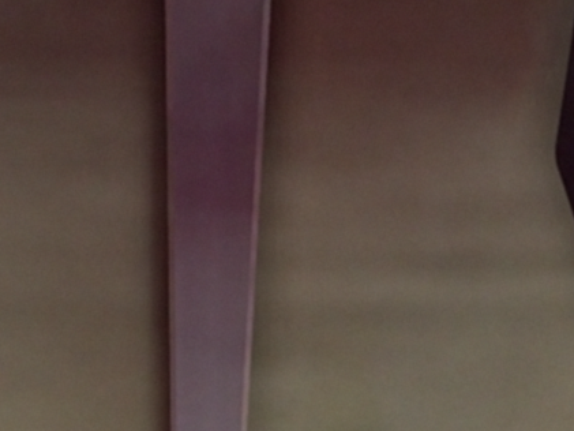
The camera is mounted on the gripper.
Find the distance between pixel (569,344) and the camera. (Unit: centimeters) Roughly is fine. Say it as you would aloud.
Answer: Eleven centimetres
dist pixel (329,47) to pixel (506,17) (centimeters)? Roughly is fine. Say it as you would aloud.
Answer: One centimetre
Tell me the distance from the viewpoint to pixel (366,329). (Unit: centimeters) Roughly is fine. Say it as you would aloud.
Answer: Ten centimetres
